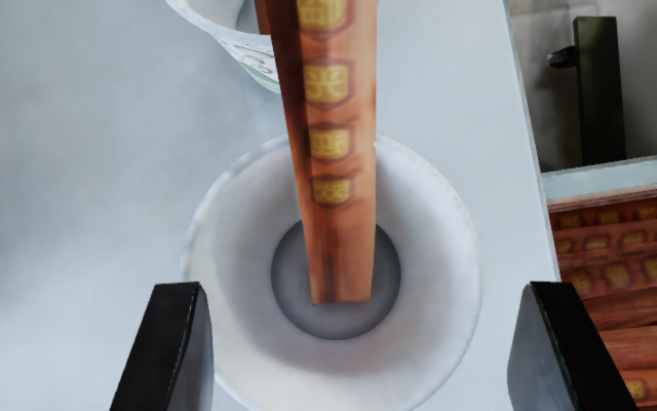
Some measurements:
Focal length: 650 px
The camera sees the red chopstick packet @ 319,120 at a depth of 17.9 cm.
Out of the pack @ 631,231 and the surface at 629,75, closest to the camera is the pack @ 631,231.
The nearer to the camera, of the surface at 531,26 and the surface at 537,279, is the surface at 537,279.
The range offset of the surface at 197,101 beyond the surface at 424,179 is 11.8 cm.
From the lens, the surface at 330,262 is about 25.6 cm away.
